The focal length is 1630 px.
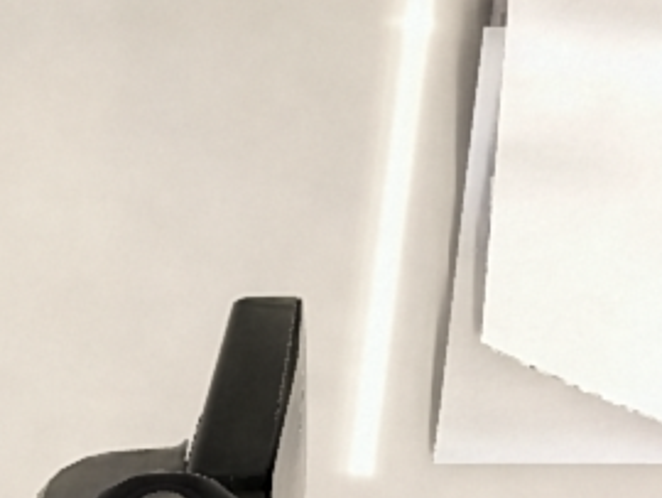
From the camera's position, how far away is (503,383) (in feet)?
0.991

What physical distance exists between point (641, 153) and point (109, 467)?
0.165 m

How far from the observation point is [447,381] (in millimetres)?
303

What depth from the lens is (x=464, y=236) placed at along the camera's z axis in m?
0.292

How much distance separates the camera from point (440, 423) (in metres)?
0.307

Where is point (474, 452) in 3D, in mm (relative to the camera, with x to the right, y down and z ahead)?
(27, 39, 310)

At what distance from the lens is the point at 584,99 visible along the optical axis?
27.5cm

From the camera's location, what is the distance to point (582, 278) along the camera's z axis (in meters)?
0.289

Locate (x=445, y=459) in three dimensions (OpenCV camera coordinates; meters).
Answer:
(0.022, 0.040, 0.311)

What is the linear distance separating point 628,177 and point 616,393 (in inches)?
1.68

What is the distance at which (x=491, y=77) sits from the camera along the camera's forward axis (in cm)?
27.6

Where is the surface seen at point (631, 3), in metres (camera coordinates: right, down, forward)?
(0.049, -0.040, 0.268)

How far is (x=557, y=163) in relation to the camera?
0.280m

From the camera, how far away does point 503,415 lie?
12.01 inches
